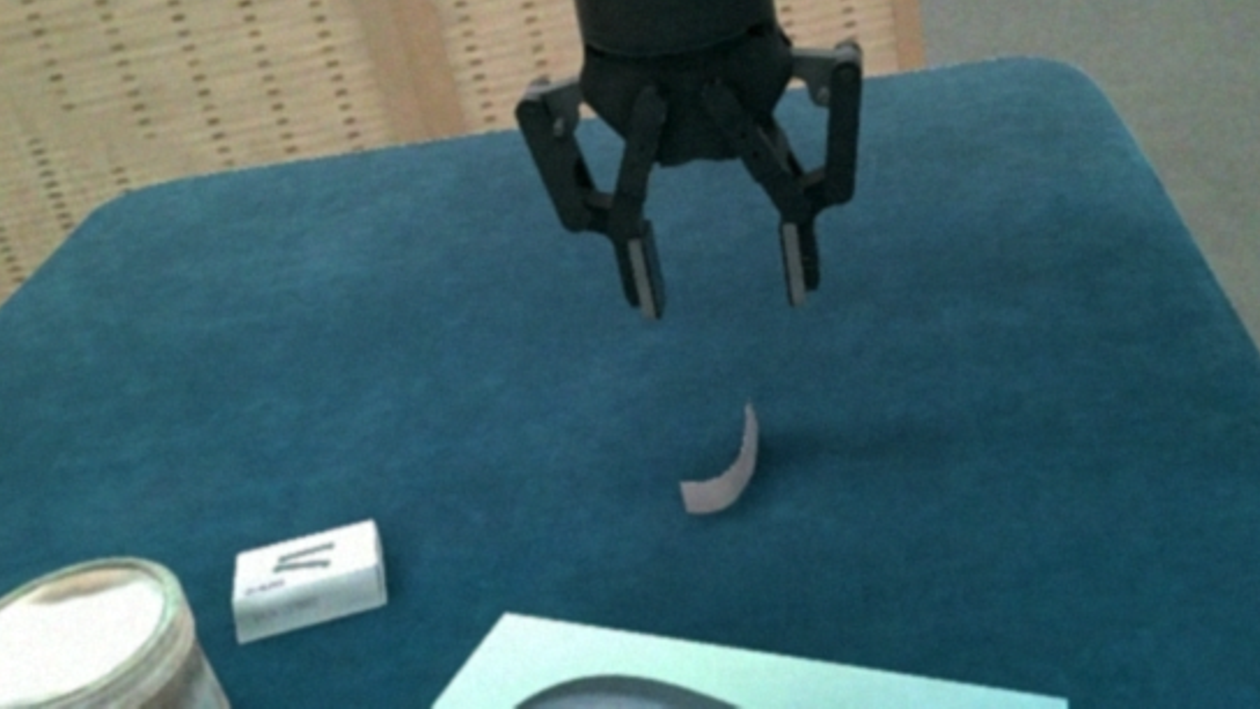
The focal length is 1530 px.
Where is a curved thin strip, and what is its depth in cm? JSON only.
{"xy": [712, 501], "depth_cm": 63.0}
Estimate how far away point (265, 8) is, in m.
1.396
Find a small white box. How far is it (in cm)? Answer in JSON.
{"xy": [334, 585], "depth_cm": 61.6}
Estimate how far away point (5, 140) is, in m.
1.402
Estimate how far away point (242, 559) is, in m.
0.636
